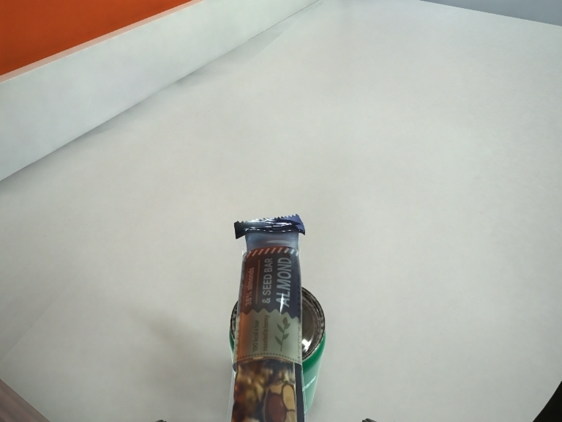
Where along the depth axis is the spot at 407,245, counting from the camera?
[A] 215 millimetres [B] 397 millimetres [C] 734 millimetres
[B] 397 millimetres
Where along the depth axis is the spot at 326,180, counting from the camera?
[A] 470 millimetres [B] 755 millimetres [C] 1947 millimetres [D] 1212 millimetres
[A] 470 millimetres
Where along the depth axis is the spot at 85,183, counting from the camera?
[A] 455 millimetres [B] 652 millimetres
[A] 455 millimetres
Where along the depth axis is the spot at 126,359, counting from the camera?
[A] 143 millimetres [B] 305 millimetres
[B] 305 millimetres
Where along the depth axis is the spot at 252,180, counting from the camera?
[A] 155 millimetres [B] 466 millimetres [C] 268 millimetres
[B] 466 millimetres
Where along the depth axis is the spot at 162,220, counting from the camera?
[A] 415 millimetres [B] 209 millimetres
[A] 415 millimetres
